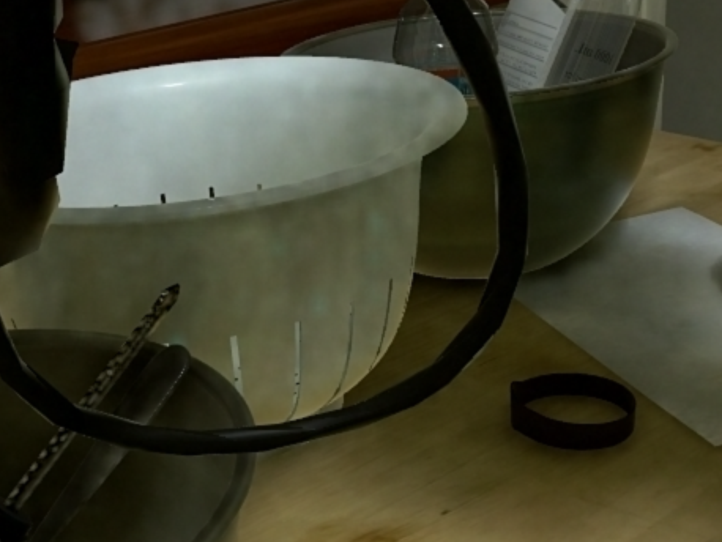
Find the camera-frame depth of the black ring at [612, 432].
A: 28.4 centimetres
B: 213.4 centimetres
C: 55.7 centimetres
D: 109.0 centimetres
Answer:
C
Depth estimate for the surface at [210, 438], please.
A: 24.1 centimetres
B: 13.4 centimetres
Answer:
A
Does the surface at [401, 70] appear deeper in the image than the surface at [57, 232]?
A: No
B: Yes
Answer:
B
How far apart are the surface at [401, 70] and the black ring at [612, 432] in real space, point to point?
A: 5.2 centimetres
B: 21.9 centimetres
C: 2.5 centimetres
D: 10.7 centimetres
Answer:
B
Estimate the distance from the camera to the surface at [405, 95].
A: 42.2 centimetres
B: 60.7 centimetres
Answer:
B
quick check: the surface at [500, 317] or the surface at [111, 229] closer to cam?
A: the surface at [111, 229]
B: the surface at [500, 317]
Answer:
B
